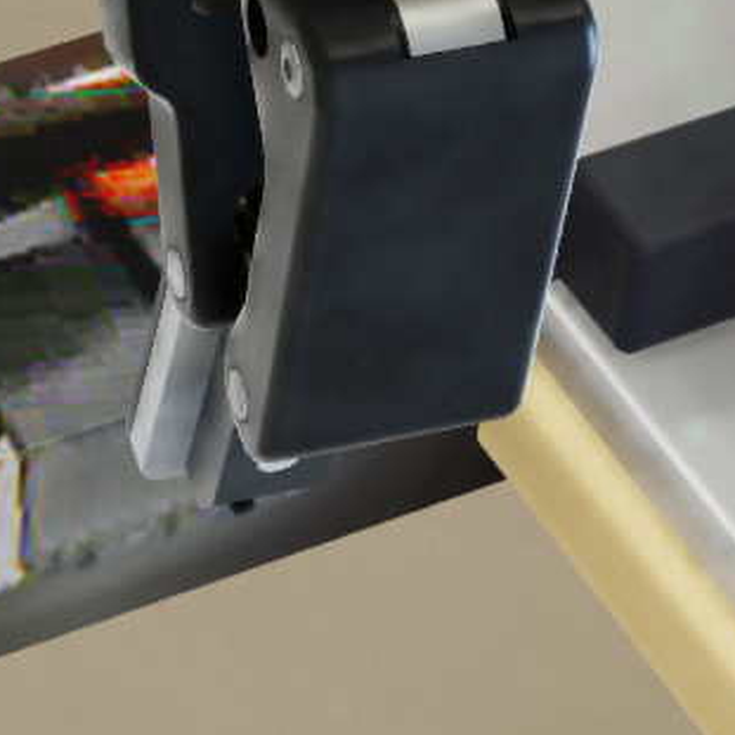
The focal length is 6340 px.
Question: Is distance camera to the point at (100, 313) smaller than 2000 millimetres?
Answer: Yes.

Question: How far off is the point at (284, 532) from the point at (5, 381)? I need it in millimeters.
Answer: 67 millimetres.

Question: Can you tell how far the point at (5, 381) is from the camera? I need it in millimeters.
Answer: 1036 millimetres.

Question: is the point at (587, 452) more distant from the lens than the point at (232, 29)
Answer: Yes.

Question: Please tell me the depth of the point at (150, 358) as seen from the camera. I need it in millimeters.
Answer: 645 millimetres.

